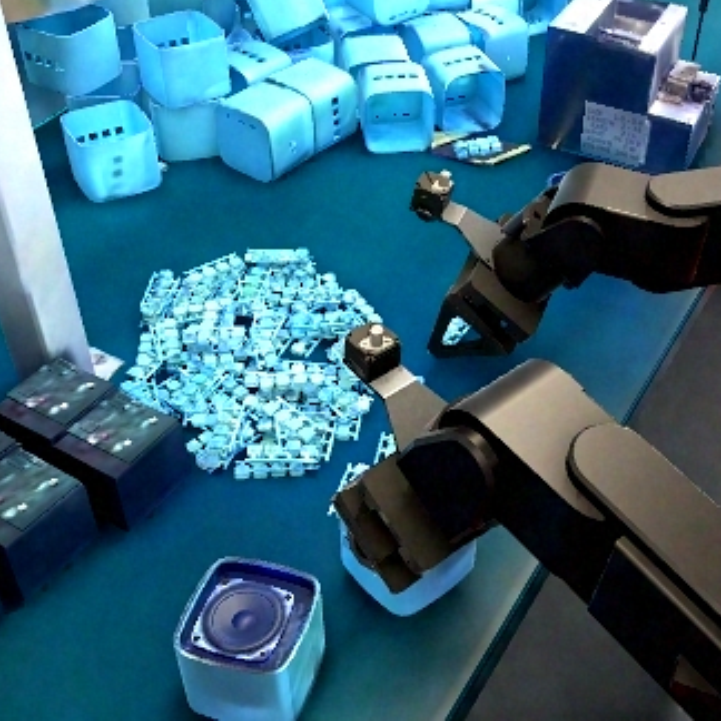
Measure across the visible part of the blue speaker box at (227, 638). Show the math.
True span ≈ 9.2 cm
Endpoints: (173, 638), (324, 638)
Span in pixels = 324 - 173 = 151 px
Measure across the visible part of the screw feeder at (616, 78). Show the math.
True span ≈ 18.5 cm
Endpoints: (545, 63), (714, 100)
Span in pixels = √((714 - 545)² + (100 - 63)²) = 173 px
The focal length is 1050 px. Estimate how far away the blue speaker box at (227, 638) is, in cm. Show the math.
Depth = focal length × true span / span in pixels = 1050 × 9.2 / 151 = 64.0 cm
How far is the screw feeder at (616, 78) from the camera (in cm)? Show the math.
Depth = focal length × true span / span in pixels = 1050 × 18.5 / 173 = 112.3 cm
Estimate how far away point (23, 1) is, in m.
1.016
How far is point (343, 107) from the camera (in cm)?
112.4
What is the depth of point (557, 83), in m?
1.114
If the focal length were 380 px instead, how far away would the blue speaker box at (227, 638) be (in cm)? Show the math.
Depth = focal length × true span / span in pixels = 380 × 9.2 / 151 = 23.2 cm
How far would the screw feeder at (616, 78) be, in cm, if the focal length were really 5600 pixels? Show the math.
Depth = focal length × true span / span in pixels = 5600 × 18.5 / 173 = 598.8 cm
